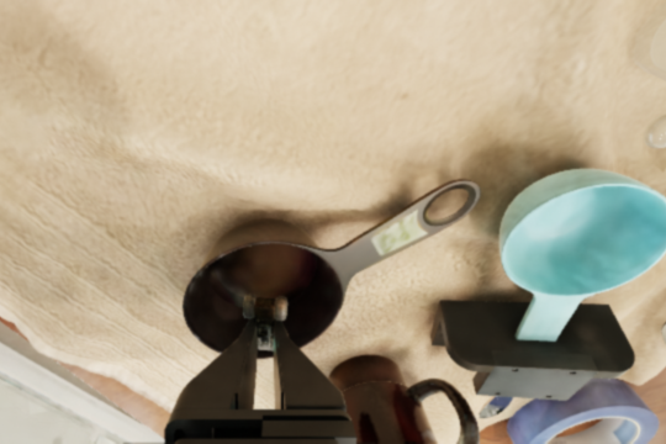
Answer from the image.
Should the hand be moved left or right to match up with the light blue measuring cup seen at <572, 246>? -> Right
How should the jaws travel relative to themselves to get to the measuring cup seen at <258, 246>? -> 6 mm left, 35 mm up, 37 mm forward
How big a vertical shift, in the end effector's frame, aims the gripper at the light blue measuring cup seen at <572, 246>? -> 41 mm up
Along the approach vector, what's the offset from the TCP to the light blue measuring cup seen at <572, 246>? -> 13 mm
